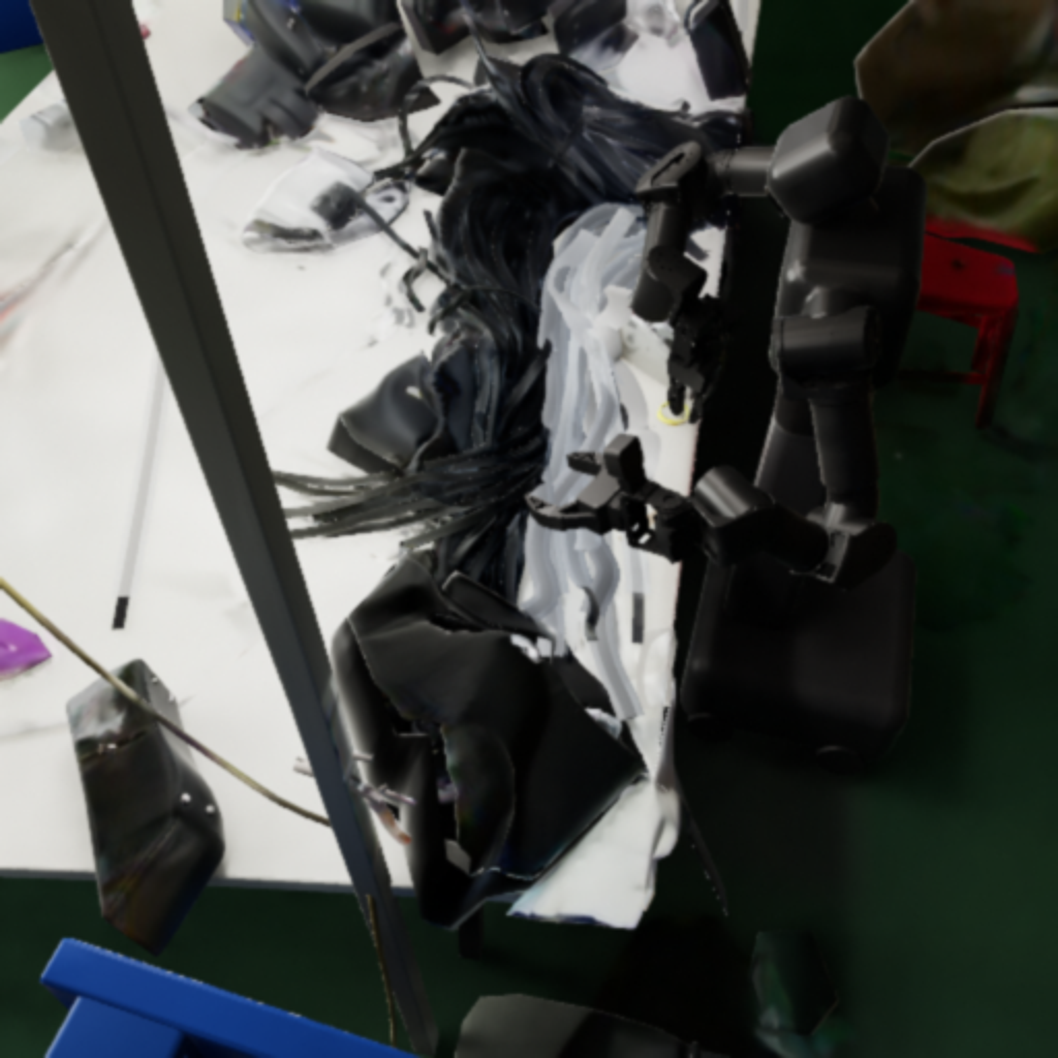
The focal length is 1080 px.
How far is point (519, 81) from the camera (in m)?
2.44
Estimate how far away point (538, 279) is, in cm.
228.1
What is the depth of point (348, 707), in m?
1.56
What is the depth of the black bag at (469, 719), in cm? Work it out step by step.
Real size: about 50.1 cm
Endpoints: (388, 569), (551, 869)
Size in the image = sqrt((551 - 388)^2 + (869 - 569)^2) = 341 px
Depth = focal length * real size / size in the image = 1080 * 50.1 / 341 = 158.7 cm
